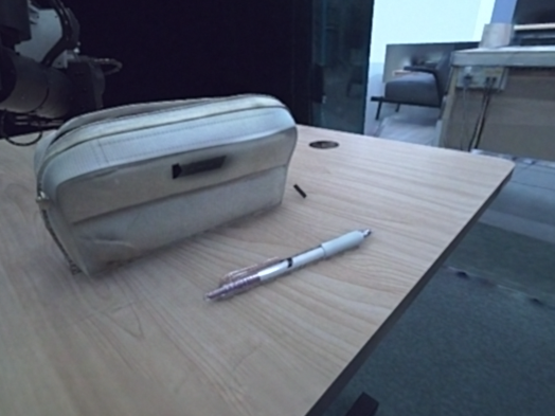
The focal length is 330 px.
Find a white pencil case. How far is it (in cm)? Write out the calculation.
Pixel: (210, 168)
Endpoints: (40, 215), (292, 117)
Size in pixels = √((292 − 40)² + (215 − 117)²) = 270 px
True size ≈ 19.5 cm
Depth = focal length × true size / size in pixels = 330 × 19.5 / 270 = 23.8 cm
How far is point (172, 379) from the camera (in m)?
0.171
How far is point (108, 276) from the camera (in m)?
0.251
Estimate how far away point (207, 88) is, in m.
1.832
